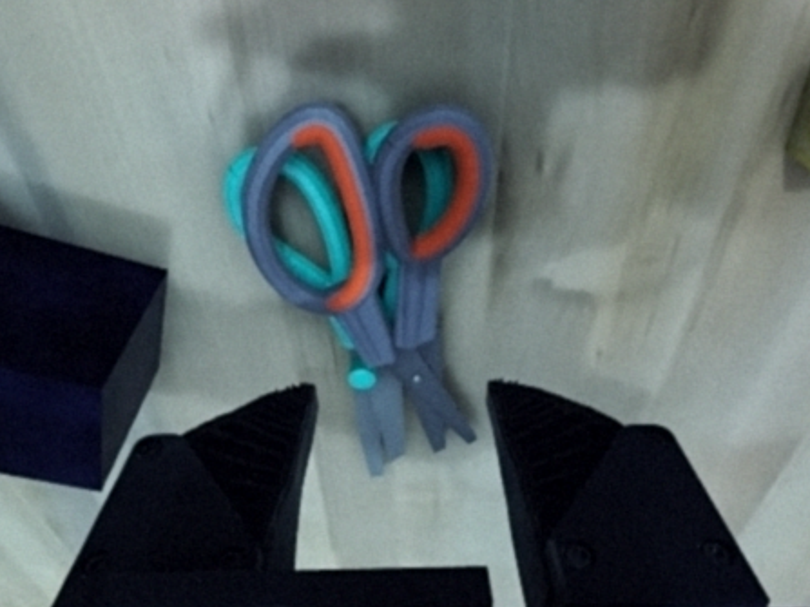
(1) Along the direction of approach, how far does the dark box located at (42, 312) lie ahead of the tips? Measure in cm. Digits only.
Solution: 0.9
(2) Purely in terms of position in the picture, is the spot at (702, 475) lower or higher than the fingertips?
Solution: Lower
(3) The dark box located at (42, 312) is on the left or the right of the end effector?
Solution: left
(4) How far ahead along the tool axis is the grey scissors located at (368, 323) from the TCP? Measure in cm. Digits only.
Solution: 3.6
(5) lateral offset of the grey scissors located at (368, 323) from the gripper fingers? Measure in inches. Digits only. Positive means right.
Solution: -0.5
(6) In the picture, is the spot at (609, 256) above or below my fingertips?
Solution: Above
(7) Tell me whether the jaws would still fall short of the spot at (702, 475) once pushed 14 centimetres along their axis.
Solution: No
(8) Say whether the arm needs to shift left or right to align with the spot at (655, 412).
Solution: right
